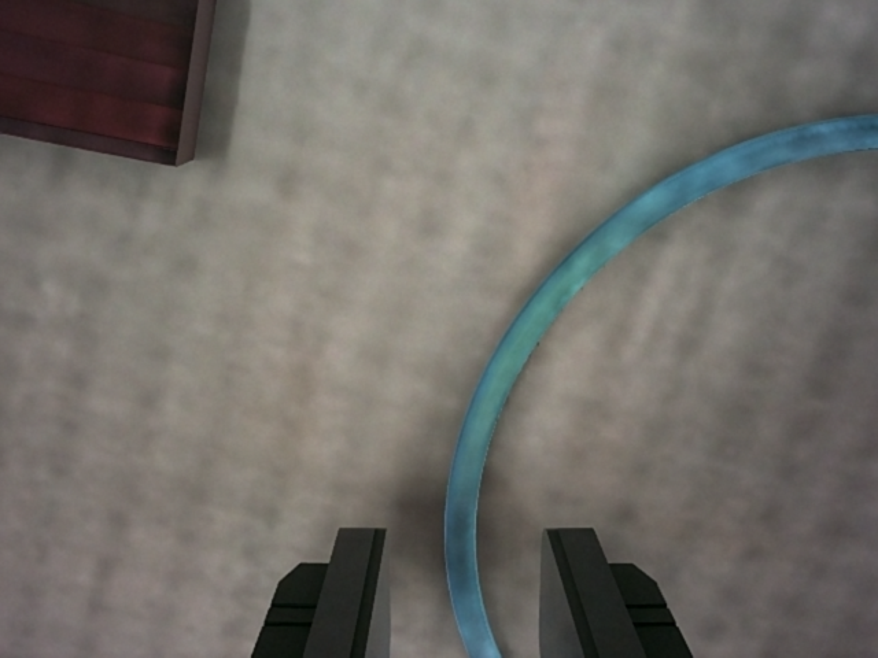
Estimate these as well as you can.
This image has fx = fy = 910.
<question>Please report the distance between the lens and the spot at pixel x=626, y=224. I need it in centimeters. Digits only.</question>
<answer>13.1</answer>
<question>Give the two-axis move, ignoring depth, that centers the gripper on the spot at pixel x=191, y=156. I need it in centimeters.</question>
<answer>left 4.0 and up 6.0</answer>
<question>What's the distance from the claw tips to the blue ring in centimeters? Digits only.</question>
<answer>2.2</answer>
